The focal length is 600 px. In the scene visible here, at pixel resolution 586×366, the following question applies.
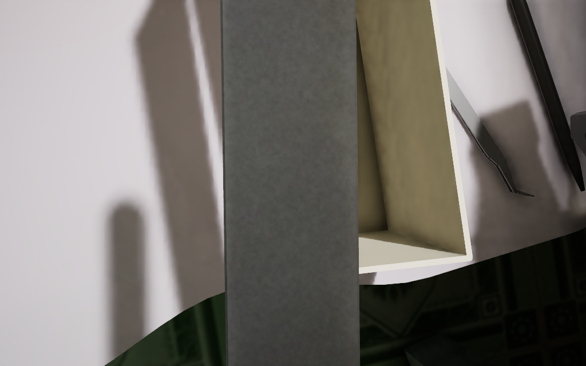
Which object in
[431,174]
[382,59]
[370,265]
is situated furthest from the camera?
[382,59]

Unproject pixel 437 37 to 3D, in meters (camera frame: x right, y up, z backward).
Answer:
(0.056, 0.056, -0.234)

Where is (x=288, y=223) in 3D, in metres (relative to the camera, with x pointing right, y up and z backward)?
(-0.001, -0.006, -0.096)

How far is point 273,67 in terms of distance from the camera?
0.312ft

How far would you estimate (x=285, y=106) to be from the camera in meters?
0.095

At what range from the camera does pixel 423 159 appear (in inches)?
10.50

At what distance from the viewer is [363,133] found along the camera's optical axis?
33.0 cm

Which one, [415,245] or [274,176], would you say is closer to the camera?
[274,176]

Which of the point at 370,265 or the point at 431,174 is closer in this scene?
the point at 370,265

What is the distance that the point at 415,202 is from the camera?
0.285 meters

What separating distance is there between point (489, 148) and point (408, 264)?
139 millimetres

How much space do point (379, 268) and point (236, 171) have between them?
0.148 metres

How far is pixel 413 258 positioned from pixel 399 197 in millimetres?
70

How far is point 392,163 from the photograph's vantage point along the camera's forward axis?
1.010 feet

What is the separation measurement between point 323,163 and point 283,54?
0.018 meters

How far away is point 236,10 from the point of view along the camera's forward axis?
0.095 m

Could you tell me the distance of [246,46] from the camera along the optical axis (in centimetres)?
9.5
